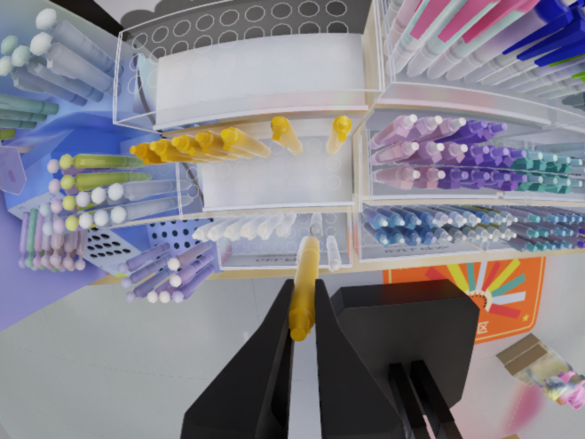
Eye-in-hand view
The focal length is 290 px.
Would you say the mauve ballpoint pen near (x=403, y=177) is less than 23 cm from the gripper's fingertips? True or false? true
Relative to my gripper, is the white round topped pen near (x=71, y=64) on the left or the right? Left, judging by the image.
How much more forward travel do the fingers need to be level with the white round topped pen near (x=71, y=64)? About 0.067 m along the axis.
